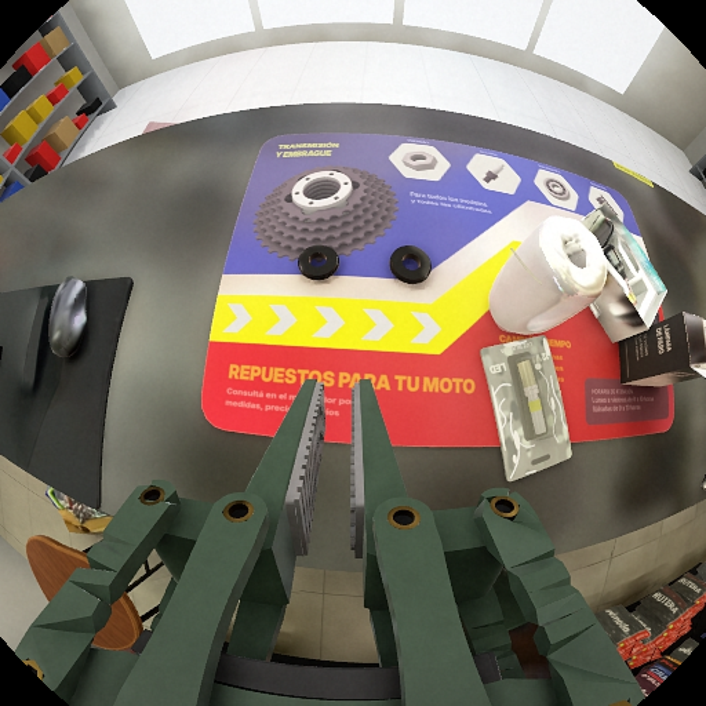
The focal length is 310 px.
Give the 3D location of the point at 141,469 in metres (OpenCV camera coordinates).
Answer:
(-0.226, 0.124, 0.263)

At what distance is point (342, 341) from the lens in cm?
28.9

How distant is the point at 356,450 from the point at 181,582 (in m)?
0.055

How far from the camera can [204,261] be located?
0.315 m

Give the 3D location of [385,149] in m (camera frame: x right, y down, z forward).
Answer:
(0.042, -0.266, 0.346)

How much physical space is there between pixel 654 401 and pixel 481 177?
0.373m

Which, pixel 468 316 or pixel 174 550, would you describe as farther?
pixel 468 316

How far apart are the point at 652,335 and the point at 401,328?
0.283 metres

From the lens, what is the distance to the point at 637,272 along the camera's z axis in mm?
262

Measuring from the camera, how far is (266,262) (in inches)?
12.17

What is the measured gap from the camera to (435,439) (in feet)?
0.877

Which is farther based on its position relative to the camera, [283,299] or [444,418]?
[283,299]

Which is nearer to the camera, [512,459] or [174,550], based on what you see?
[174,550]

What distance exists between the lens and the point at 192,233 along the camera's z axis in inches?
12.78

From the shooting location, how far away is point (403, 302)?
0.973 feet

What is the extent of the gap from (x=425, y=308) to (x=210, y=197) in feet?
0.984

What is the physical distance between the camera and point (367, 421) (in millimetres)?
93

